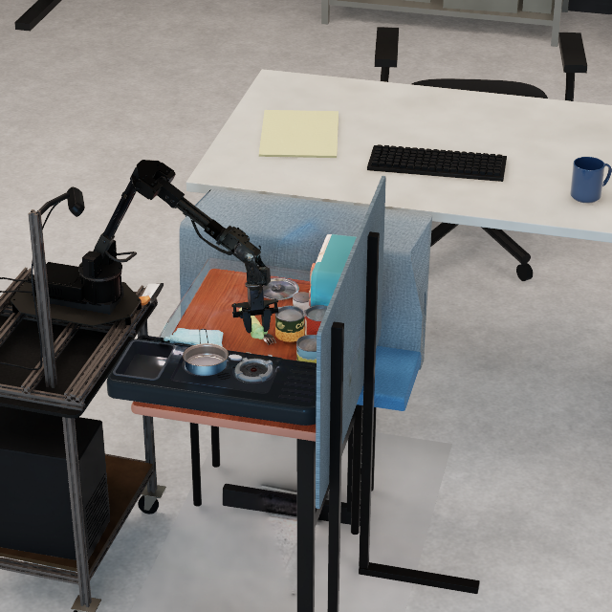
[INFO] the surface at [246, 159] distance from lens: 4.3 meters
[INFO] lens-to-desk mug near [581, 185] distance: 4.0 meters
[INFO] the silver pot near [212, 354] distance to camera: 3.4 meters
